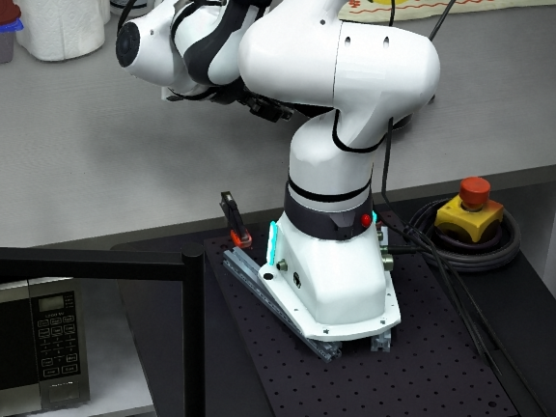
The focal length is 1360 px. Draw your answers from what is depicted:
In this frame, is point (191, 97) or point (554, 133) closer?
point (191, 97)

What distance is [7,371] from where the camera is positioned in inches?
90.38

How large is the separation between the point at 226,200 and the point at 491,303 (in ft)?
1.397

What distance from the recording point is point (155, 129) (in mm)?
2363

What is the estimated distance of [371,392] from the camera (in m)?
1.780

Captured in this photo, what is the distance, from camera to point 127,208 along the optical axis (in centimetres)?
217.6

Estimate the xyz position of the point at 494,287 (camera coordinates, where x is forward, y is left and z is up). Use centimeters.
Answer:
(198.4, -31.6, -11.5)

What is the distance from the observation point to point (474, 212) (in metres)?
2.028

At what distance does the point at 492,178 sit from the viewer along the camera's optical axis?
7.504 ft

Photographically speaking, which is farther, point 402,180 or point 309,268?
point 402,180

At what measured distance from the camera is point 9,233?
83.37 inches

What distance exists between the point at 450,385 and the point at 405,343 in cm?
9.7

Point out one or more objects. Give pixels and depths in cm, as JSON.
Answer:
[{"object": "emergency stop button", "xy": [465, 208], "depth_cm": 202.9}]

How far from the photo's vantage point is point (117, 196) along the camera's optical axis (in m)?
2.203

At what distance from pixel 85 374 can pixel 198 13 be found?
0.707 m

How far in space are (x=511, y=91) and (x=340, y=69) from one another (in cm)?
89.1

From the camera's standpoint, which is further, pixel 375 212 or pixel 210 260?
pixel 210 260

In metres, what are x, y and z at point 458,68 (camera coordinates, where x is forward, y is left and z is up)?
(2.557, -0.338, 0.264)
